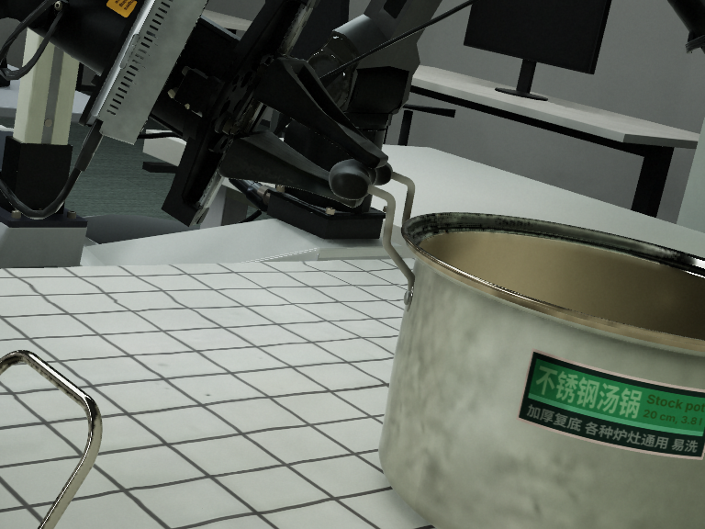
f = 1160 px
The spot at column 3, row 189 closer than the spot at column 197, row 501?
no
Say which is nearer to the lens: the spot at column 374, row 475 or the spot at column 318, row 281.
the spot at column 374, row 475
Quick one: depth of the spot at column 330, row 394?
707 mm
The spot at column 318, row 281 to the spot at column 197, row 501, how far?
448 mm
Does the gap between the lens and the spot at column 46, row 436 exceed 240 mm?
yes
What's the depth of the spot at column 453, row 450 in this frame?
532 mm
